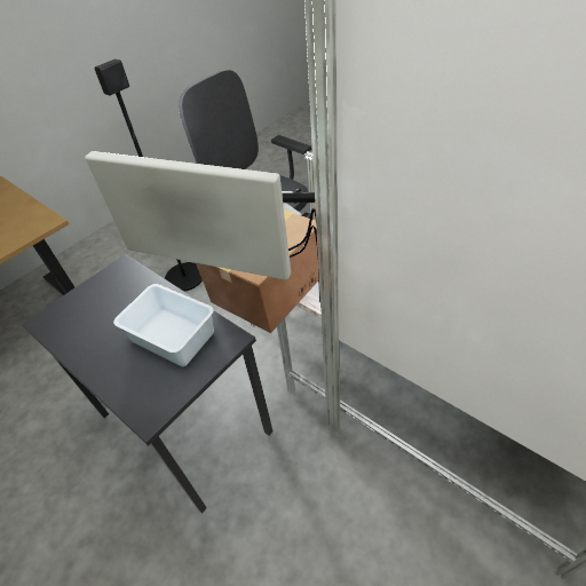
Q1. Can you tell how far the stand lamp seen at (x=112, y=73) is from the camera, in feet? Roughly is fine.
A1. 6

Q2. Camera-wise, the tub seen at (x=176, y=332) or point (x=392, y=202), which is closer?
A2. point (x=392, y=202)

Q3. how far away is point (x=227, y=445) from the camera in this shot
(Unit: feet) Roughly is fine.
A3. 7

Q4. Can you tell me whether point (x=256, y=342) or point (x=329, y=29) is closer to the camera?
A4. point (x=329, y=29)

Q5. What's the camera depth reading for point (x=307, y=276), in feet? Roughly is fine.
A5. 5

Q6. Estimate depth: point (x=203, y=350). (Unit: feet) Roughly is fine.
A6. 5

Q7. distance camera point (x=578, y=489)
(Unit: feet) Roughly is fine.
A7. 6

